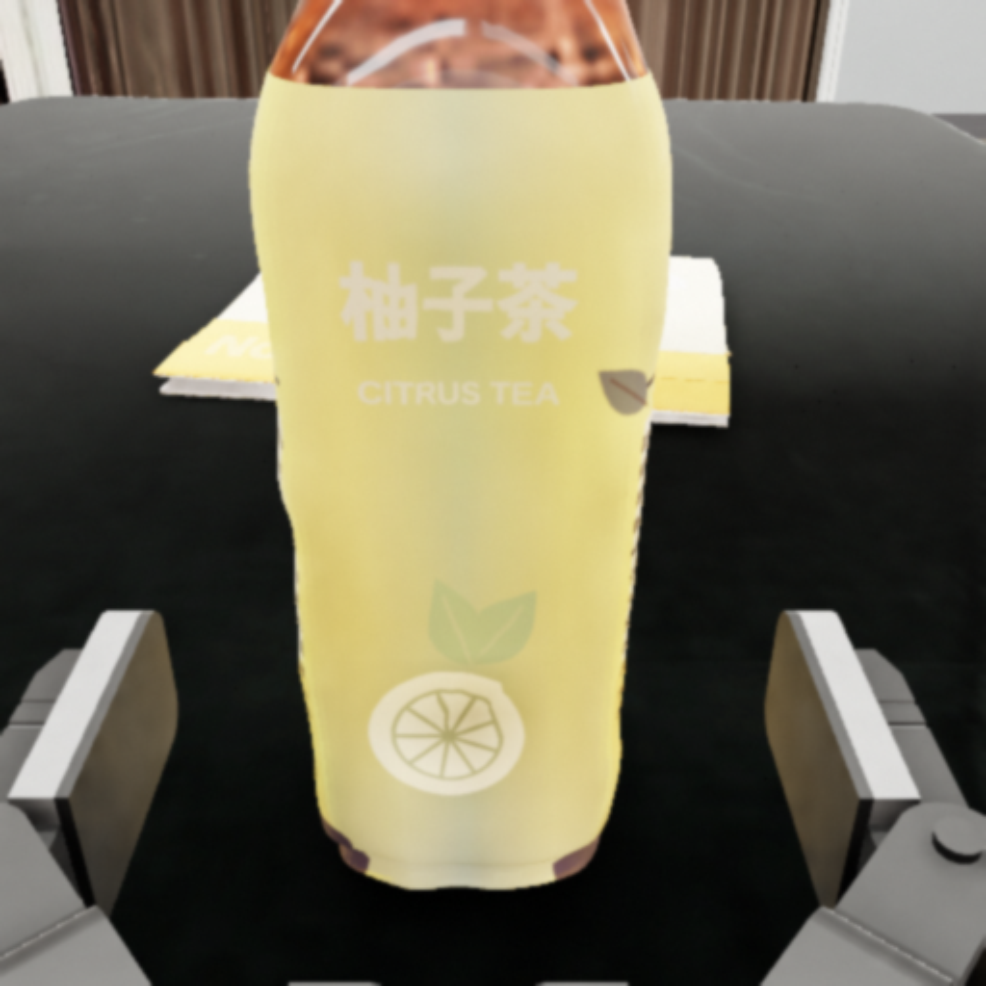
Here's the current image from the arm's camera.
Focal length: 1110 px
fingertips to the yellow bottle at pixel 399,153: 6.9 cm
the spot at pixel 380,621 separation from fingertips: 2.7 cm
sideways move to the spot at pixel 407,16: 0.8 cm to the left
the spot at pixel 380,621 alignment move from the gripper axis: 1.6 cm to the left, 1.1 cm down
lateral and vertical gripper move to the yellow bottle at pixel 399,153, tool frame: 0.9 cm to the left, 6.5 cm up
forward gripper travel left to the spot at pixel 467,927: 1.6 cm
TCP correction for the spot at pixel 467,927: 0.2 cm to the left, 8.3 cm down
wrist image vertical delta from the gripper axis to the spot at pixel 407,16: 8.1 cm up
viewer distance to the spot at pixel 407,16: 14.3 cm
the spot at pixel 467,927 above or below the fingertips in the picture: below
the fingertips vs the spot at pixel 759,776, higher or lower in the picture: higher
